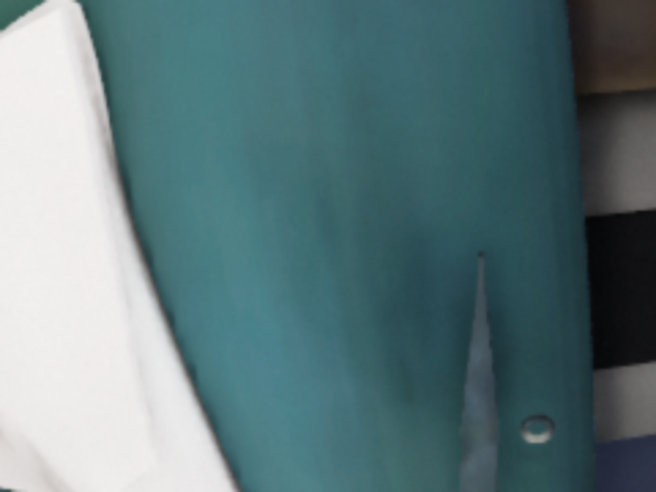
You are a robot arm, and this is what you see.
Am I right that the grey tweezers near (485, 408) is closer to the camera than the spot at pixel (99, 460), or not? yes
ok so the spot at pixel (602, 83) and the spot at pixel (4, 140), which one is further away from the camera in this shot the spot at pixel (602, 83)
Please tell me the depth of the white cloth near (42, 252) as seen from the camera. 16.6 centimetres
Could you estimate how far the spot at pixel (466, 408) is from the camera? 15.5 centimetres
